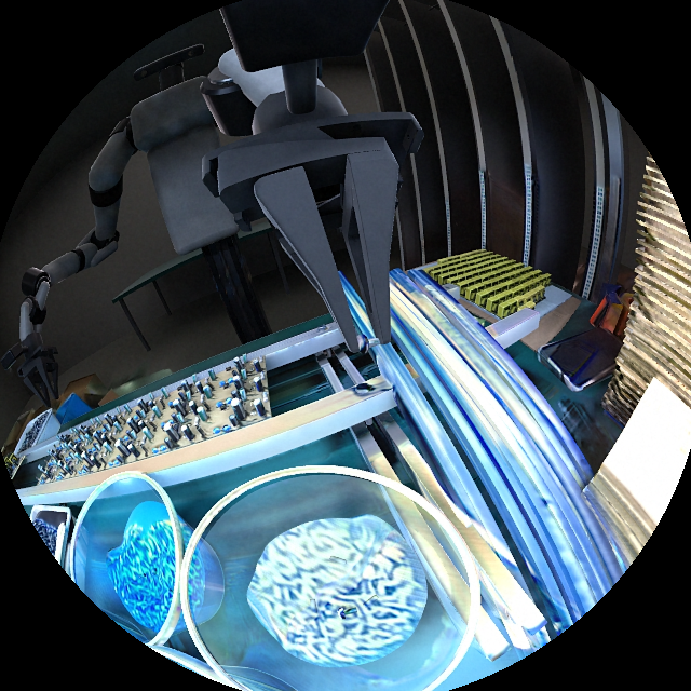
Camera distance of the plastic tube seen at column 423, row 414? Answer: 14.4 cm
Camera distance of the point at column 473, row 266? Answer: 44.5 cm
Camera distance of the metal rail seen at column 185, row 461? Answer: 14.2 cm
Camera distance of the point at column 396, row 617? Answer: 8.0 cm
